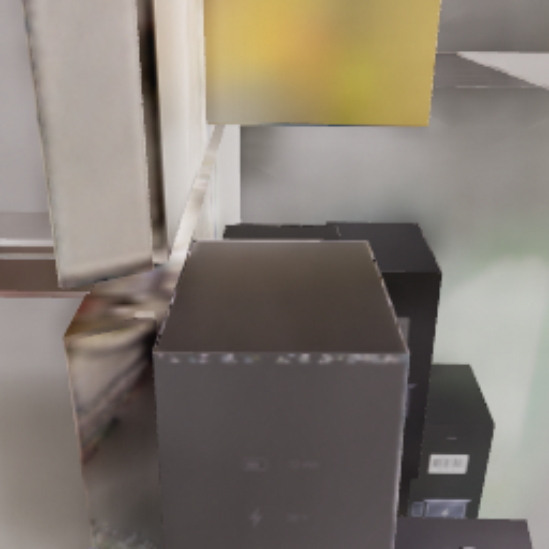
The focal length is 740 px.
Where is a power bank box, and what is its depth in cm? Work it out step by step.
Position in the image: (249, 354)
Edges: (159, 458), (400, 458)
Size in pixels = 400 − 159 = 241 px
True size ≈ 7.0 cm
Depth = focal length × true size / size in pixels = 740 × 7.0 / 241 = 21.5 cm
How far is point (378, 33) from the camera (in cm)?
33.9
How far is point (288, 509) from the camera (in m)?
0.222
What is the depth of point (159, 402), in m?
0.208
